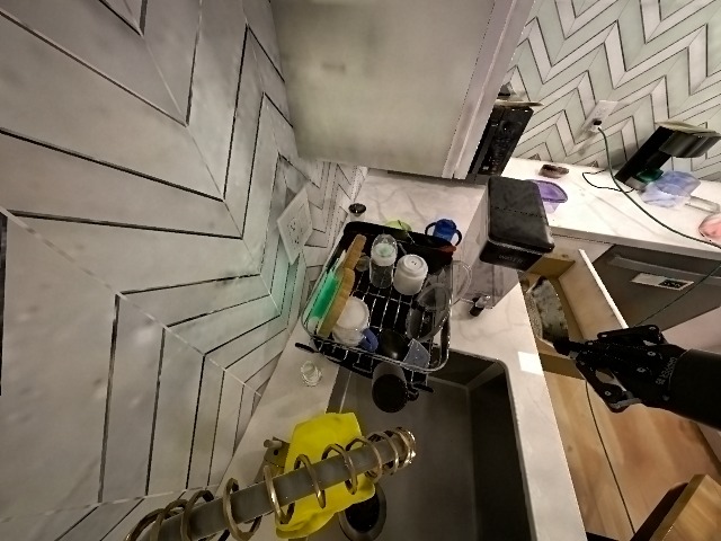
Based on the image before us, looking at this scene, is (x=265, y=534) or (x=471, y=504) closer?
(x=265, y=534)

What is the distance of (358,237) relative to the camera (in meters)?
0.55

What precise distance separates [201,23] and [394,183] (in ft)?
3.23

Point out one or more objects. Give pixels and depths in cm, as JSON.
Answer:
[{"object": "upturned mug", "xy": [404, 281], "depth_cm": 58.2}, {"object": "clear water dispenser", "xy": [507, 269], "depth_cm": 54.1}, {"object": "baby bottle", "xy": [384, 272], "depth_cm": 57.5}, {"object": "dish rack", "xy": [326, 346], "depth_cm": 57.6}]

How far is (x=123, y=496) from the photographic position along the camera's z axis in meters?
0.24

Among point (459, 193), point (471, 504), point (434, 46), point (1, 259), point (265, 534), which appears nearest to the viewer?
point (1, 259)

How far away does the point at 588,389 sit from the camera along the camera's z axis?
1.39 m

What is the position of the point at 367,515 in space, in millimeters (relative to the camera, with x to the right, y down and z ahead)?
(19, 639, 589)

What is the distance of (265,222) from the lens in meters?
0.39

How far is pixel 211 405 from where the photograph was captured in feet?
1.14

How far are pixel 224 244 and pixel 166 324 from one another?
116 millimetres

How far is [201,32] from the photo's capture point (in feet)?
0.73

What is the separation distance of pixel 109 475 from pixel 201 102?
0.39 m

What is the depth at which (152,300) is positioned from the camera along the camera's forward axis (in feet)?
0.75

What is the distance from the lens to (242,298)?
372 millimetres

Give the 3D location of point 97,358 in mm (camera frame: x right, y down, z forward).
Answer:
(-226, 76, 194)

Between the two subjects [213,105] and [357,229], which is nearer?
[213,105]

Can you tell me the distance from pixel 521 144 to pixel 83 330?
5.844ft
